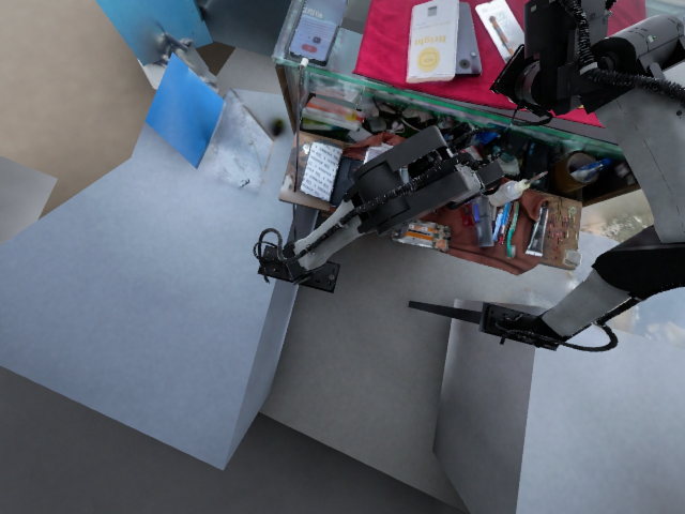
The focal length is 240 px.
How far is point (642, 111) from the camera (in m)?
0.250
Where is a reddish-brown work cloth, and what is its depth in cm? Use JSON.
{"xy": [461, 241], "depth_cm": 66.2}
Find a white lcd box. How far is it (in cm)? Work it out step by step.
Pixel: (425, 32)
Edge pixels: (408, 40), (456, 43)
Apparent size = √((456 − 408)² + (43 − 40)²) = 48 px
Actual size ≈ 9.5 cm
Distance from the camera = focal length × actual size / apparent size = 240 × 9.5 / 48 = 47.5 cm
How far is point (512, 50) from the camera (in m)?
0.501
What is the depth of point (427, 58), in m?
0.470
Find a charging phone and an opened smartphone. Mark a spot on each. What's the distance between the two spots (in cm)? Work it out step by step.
Charging phone: pixel (307, 33), depth ≈ 47.9 cm
Opened smartphone: pixel (413, 231), depth ≈ 65.4 cm
Difference across the image ≈ 46.9 cm
Depth difference = 65.4 − 47.9 = 17.5 cm
Distance = √(difference across the image² + depth difference²) = √(46.9² + 17.5²) = 50.1 cm
